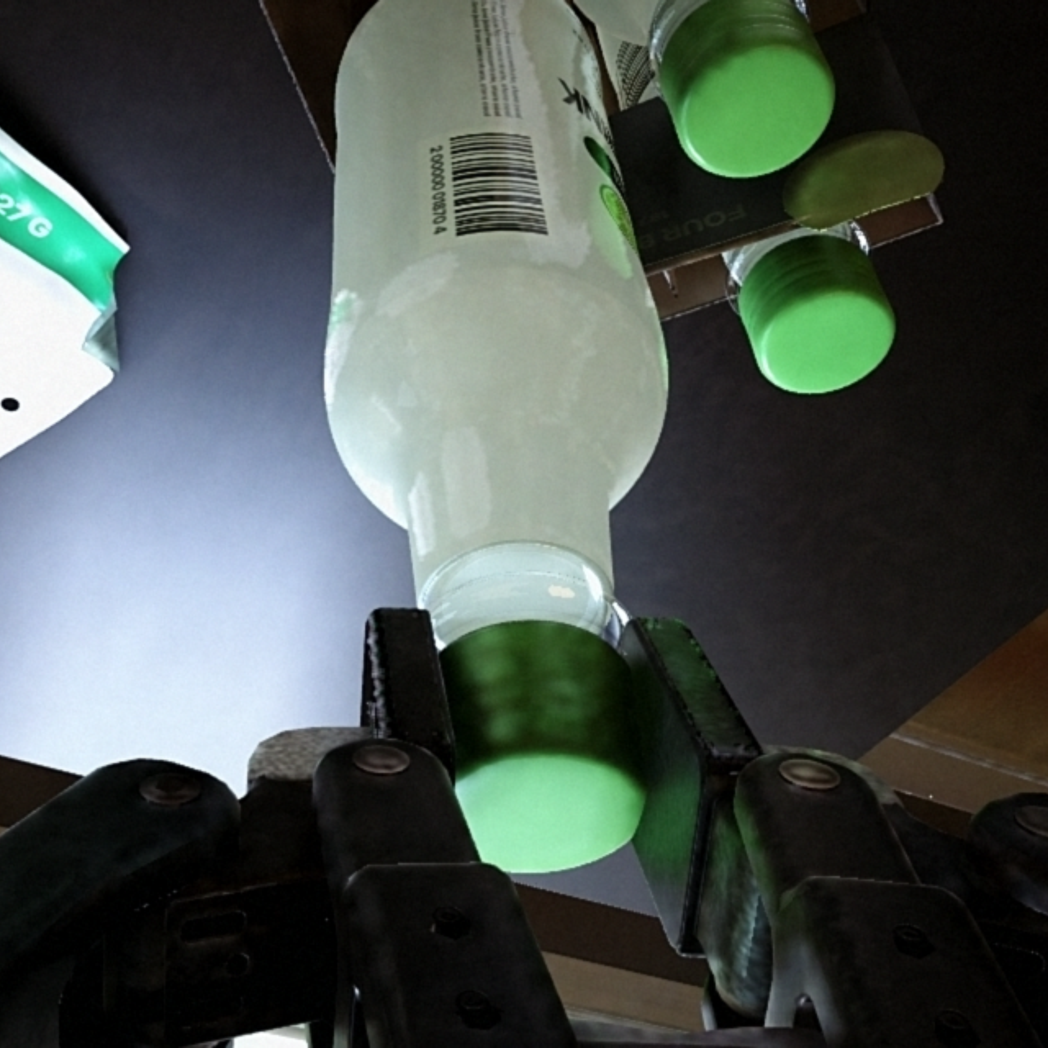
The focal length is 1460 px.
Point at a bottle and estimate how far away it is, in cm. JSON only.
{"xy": [521, 434], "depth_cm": 18.3}
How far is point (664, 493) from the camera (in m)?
0.535
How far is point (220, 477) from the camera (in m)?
0.525
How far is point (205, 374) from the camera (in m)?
0.490
